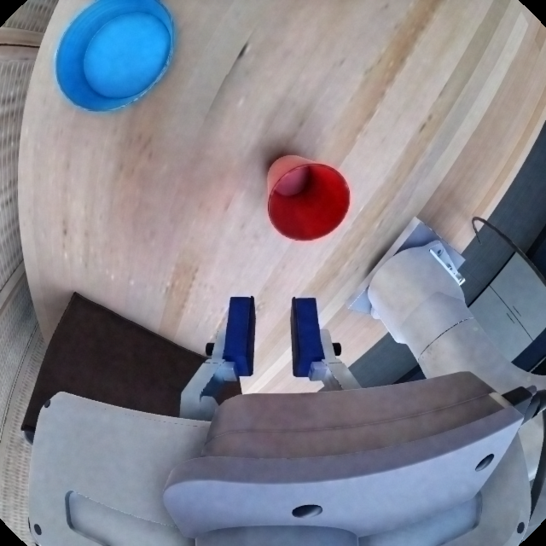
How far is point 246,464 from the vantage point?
36 millimetres

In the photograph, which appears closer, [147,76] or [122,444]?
[122,444]

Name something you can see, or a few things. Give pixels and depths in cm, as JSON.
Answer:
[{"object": "red cup", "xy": [308, 192], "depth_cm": 28.4}, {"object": "blue bowl", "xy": [136, 40], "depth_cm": 14.4}]

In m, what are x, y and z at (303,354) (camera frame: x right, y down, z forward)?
(0.012, 0.034, 0.100)

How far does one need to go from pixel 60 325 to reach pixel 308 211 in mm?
372

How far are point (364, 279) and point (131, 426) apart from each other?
16.27 inches

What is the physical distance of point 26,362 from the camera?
1.515 feet

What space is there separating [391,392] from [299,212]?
236 millimetres

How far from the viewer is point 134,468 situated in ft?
0.181

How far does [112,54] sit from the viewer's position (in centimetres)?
14.5

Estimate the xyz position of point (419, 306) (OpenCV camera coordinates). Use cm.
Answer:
(20.7, 4.8, 31.5)

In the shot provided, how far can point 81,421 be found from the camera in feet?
0.208

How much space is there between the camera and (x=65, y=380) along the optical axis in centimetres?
22.9

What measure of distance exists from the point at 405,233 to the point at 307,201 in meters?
0.190

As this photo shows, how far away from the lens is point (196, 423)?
0.071 meters

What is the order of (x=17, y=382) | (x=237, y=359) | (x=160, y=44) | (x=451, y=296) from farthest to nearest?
(x=17, y=382), (x=451, y=296), (x=160, y=44), (x=237, y=359)

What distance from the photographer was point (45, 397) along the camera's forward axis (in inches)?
7.59

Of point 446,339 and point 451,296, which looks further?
point 451,296
